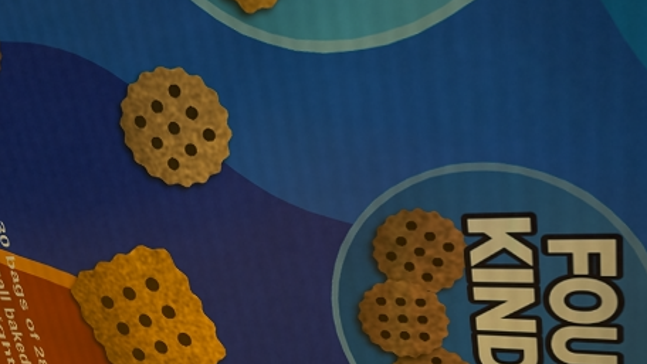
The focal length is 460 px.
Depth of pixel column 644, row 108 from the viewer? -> 85 mm
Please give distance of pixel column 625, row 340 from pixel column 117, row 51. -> 127 mm
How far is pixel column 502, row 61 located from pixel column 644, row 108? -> 26 mm
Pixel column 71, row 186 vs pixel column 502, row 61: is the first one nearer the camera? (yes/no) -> no
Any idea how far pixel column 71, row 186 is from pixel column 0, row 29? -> 43 mm
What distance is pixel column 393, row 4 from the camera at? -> 89 mm
